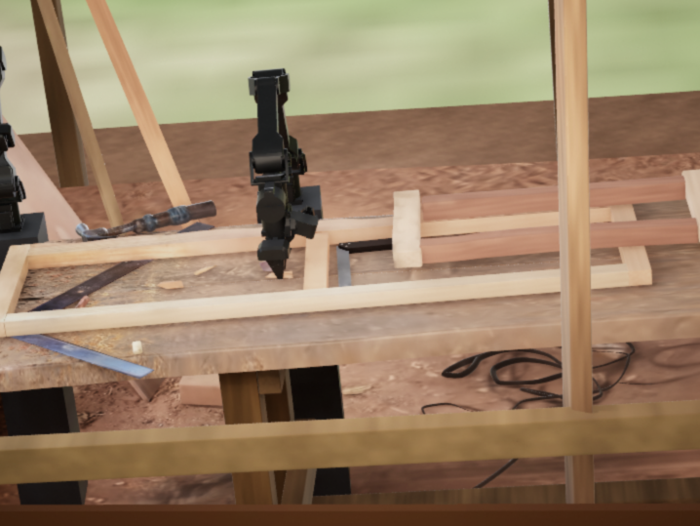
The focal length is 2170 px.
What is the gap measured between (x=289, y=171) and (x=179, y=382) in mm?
1325

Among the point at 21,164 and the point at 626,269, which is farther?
the point at 21,164

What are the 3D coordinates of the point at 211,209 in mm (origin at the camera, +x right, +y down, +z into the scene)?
(-303, -117, 4739)

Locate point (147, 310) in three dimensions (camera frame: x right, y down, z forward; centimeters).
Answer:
(-39.5, 9.3, 424.3)

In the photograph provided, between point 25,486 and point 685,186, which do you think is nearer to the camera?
point 685,186

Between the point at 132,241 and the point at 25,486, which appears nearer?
the point at 132,241

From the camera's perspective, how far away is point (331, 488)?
5.01 metres

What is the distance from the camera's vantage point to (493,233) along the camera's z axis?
4327 mm

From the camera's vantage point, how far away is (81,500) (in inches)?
197.29

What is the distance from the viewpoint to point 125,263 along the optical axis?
14.900ft

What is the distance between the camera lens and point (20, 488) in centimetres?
499.1

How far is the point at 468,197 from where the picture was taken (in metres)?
4.51

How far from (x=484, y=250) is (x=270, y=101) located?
1.721 feet

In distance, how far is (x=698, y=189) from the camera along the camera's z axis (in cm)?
443.1

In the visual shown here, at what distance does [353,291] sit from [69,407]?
1.01m

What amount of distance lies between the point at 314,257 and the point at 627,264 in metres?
0.64

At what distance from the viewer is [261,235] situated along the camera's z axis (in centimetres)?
436.2
